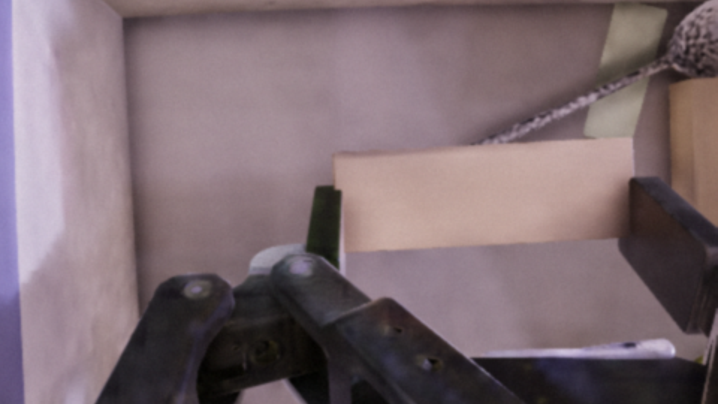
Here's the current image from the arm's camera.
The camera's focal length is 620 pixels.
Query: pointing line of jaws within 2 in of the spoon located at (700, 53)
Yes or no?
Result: No.
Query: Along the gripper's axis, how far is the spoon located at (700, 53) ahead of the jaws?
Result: Approx. 0.094 m.
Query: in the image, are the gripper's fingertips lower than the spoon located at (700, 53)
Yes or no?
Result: Yes.
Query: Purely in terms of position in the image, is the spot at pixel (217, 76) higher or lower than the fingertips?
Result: Higher.
